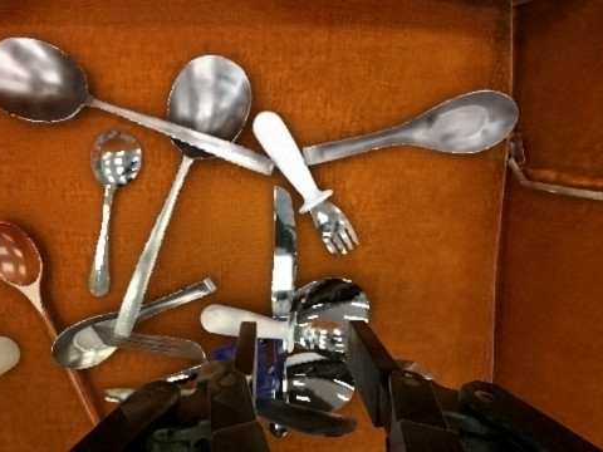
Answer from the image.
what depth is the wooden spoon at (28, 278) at About 0.23 m.
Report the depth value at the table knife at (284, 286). About 0.25 m.
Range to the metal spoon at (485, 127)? About 0.25 m.
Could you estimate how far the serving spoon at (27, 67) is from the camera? About 0.21 m.
